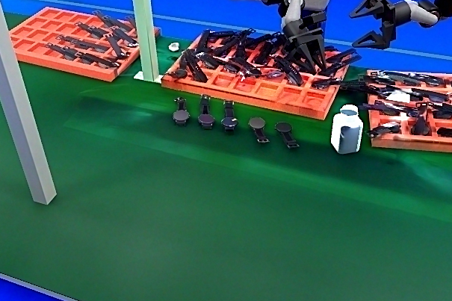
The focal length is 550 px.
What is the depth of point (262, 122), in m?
1.483
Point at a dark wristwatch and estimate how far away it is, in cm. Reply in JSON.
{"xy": [229, 127], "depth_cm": 146.9}
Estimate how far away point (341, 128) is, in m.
1.341
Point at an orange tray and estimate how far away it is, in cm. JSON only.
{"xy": [48, 33], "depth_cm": 193.5}
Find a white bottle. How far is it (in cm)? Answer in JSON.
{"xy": [342, 143], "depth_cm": 136.3}
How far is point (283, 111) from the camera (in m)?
1.544
